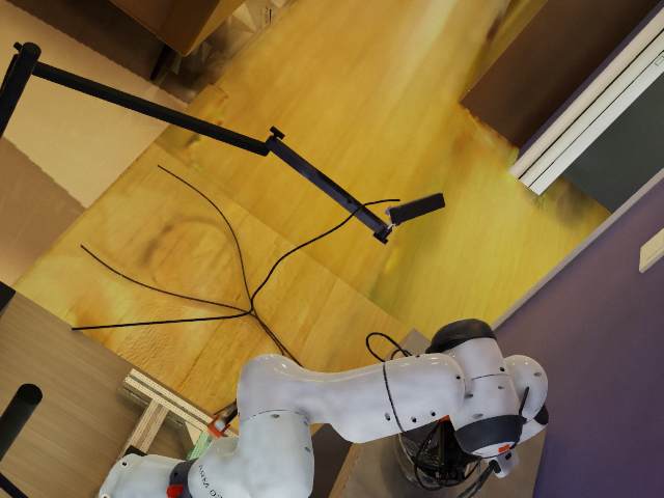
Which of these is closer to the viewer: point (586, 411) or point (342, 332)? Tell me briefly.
Point (586, 411), I think.
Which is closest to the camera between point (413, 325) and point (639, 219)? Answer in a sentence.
The closer one is point (639, 219).
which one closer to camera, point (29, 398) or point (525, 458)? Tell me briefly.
Going with point (29, 398).
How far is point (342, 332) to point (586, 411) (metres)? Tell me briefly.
Around 1.29 m.
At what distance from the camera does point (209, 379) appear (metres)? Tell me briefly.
Around 3.12 m.
